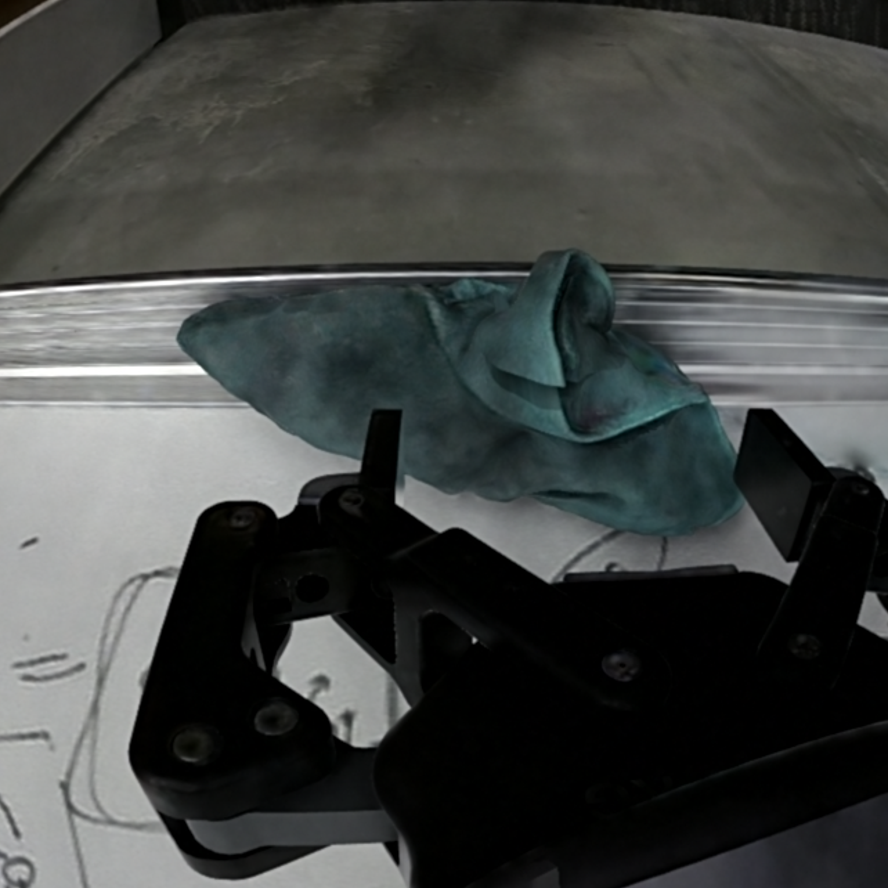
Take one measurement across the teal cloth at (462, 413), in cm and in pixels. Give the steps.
Physical size ≈ 9.4 cm
Edge pixels: (445, 493), (490, 282)
Size in pixels = sqrt((490 - 445)^2 + (493 - 282)^2) = 216 px
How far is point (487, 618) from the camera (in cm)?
8.0
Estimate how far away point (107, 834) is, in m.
0.189
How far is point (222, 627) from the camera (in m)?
0.083
